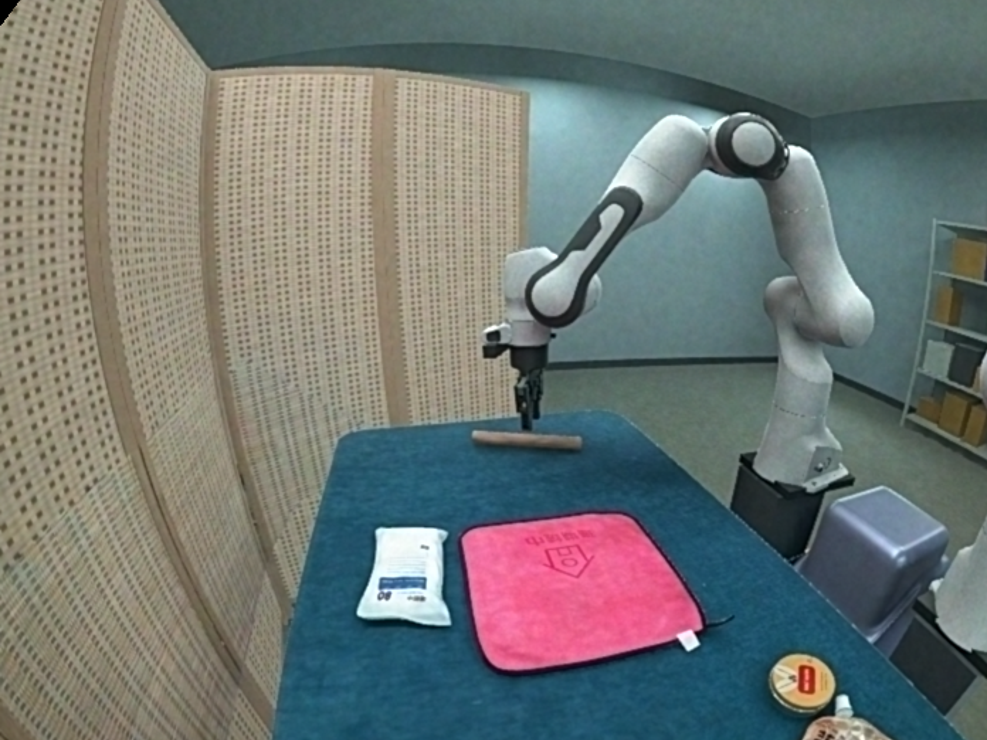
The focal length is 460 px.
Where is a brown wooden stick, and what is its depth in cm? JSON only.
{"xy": [570, 443], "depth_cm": 96.8}
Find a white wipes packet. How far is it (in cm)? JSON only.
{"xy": [400, 579], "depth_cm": 53.8}
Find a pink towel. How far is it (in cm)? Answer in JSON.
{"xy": [516, 572], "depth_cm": 60.0}
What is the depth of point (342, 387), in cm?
127.3
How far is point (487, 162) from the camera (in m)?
1.308
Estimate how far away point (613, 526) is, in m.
0.705
